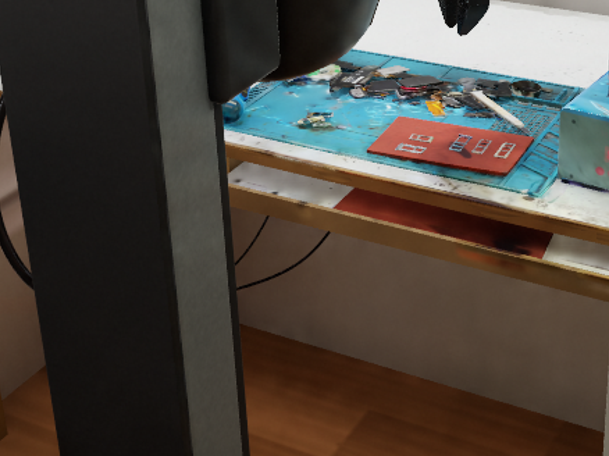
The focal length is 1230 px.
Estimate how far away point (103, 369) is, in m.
1.022
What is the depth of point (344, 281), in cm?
232.6
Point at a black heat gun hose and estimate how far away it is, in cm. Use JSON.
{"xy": [13, 255], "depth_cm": 166.4}
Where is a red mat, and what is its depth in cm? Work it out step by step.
Pixel: (385, 146)
Endpoints: (380, 134), (521, 157)
Apparent size = sqrt((521 - 380)^2 + (157 - 134)^2) = 143 px
Actual size: about 17.6 cm
Distance = focal length * actual size / apparent size = 1230 * 17.6 / 143 = 151.4 cm
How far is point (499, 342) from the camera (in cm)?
219.9
